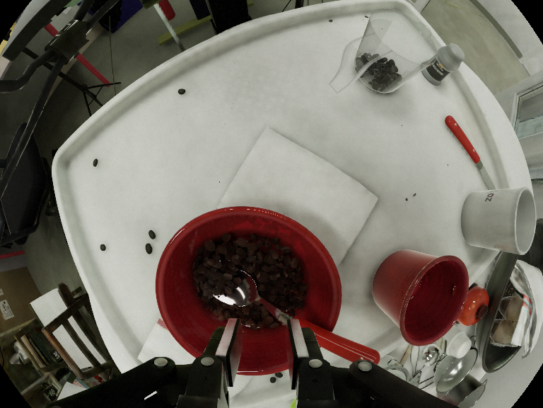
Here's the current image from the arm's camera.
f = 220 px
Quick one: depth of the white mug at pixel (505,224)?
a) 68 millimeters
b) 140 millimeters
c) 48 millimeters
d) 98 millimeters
b
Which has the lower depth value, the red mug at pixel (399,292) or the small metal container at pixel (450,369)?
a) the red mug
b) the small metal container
a
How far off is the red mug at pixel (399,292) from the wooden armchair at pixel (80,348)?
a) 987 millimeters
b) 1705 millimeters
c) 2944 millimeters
a
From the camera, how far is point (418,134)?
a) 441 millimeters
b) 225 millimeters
b
